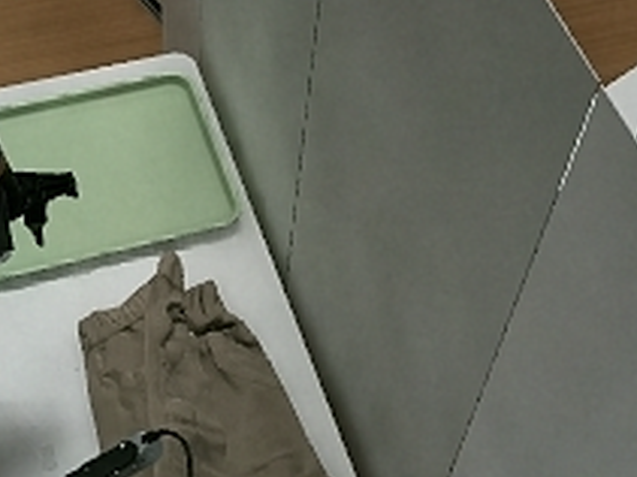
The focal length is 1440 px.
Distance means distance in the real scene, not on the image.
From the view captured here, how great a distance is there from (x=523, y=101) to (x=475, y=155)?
0.113m

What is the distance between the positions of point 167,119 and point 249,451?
0.488m

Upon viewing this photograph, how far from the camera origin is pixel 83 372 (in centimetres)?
165.3

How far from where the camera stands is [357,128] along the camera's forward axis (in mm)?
1358

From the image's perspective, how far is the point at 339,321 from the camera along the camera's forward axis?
1.594 meters

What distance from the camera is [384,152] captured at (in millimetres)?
1304

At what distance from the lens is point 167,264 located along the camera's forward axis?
1.619m

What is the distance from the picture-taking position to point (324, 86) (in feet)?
4.657

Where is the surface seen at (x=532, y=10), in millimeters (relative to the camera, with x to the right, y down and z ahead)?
(141, -150, 953)

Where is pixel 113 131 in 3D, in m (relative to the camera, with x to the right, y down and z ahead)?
(-0.263, -0.137, 1.851)

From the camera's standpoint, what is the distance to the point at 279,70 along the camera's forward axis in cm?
157.4

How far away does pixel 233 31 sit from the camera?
1.746m

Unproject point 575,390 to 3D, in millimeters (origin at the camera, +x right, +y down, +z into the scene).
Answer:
(186, 111, 1046)

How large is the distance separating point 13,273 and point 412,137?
660mm

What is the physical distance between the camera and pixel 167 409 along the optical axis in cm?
146.5
